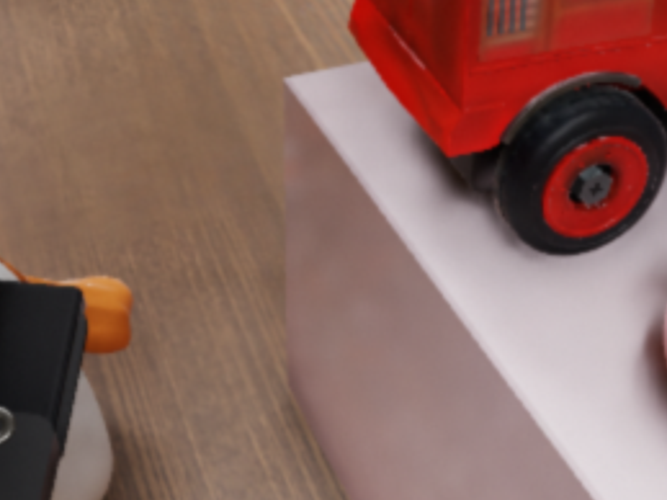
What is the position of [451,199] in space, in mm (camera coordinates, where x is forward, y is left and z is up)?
(298, -23, 10)

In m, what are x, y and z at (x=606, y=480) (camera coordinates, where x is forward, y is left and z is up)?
(0.237, -0.043, -0.036)

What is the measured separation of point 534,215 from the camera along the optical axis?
27.2 cm

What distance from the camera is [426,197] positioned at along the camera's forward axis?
299mm

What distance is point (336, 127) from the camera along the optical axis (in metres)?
0.319

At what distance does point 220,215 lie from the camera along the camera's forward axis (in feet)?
1.485

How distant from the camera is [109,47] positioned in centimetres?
53.2

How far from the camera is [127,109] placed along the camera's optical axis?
50.0cm

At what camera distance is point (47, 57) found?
52.6 cm

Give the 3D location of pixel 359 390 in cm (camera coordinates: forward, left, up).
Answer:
(33.3, -0.6, -3.1)

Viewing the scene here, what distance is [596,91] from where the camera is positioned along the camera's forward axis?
0.884ft

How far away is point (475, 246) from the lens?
286 millimetres
